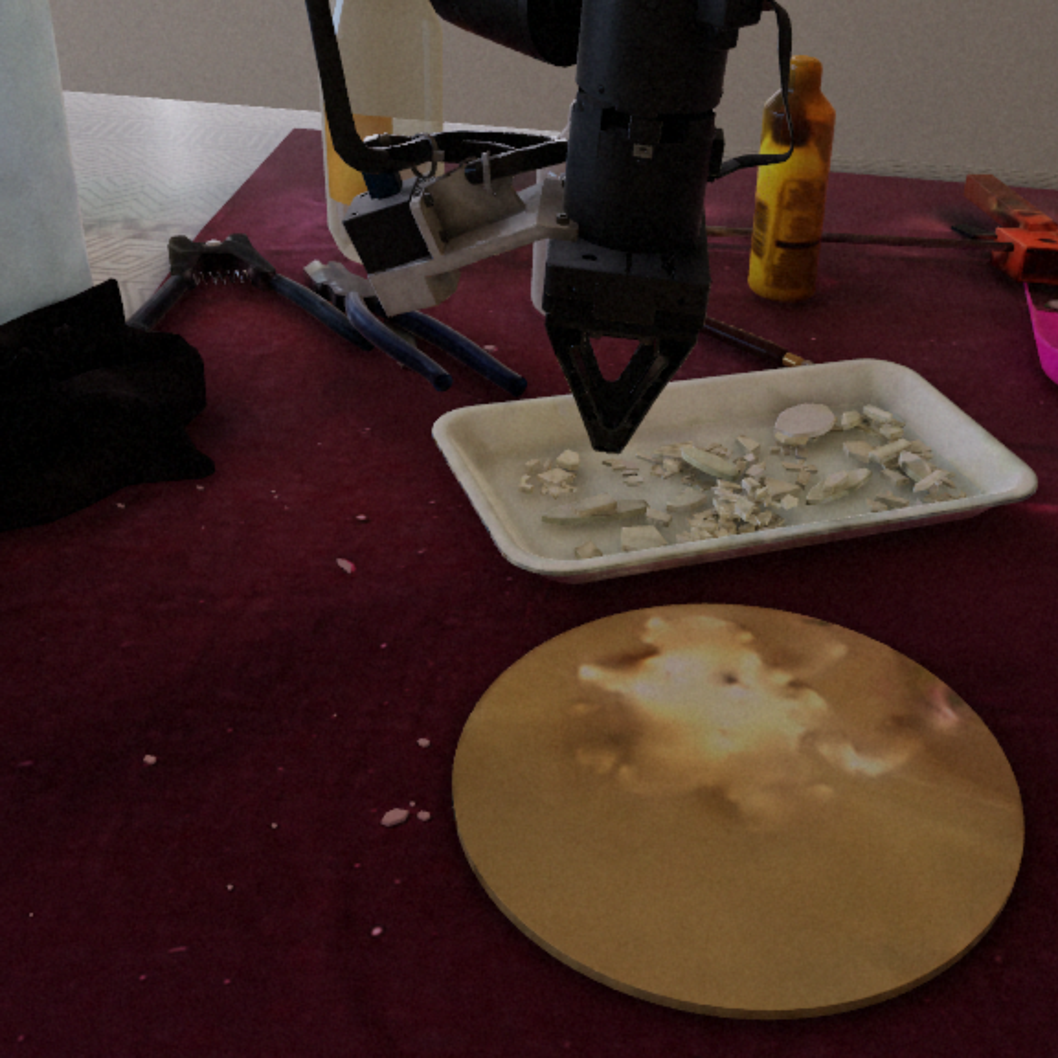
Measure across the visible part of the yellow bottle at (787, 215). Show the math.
Physical span ~ 13.0 cm
Opposite edges: (778, 301), (802, 94)
Apparent span = sqrt((802 - 778)**2 + (301 - 94)**2) = 208 px
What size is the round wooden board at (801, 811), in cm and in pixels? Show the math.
Physical span ~ 20.2 cm
Opposite edges: (454, 811), (1023, 811)
Apparent span = 1023 - 454 = 569 px
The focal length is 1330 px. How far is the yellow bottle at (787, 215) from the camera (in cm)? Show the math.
Distance from the camera = focal length * physical span / apparent span = 1330 * 13.0 / 208 = 83.1 cm
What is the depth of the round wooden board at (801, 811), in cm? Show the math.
Distance from the camera = focal length * physical span / apparent span = 1330 * 20.2 / 569 = 47.2 cm
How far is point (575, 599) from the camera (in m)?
0.571
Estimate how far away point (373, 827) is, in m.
0.451
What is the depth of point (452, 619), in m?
0.551
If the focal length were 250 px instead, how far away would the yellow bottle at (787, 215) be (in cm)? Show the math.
Distance from the camera = focal length * physical span / apparent span = 250 * 13.0 / 208 = 15.6 cm
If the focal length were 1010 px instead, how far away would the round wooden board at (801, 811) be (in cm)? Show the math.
Distance from the camera = focal length * physical span / apparent span = 1010 * 20.2 / 569 = 35.9 cm
